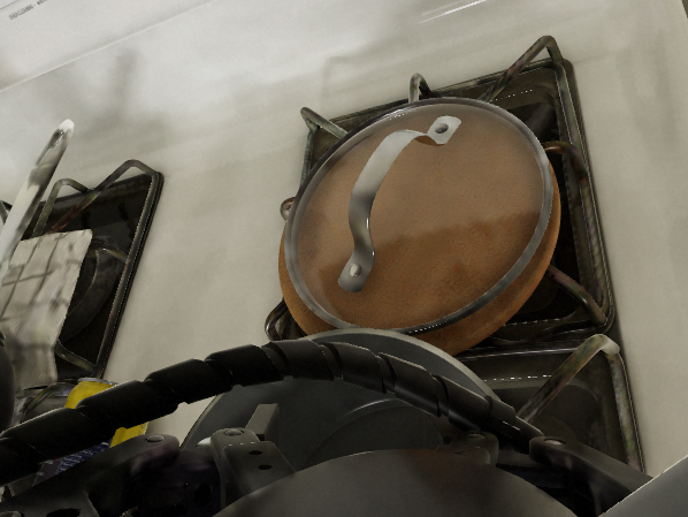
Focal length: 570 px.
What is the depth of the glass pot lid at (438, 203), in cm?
33.0
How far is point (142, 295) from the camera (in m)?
0.501
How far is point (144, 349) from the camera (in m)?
0.465
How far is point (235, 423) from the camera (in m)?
0.270
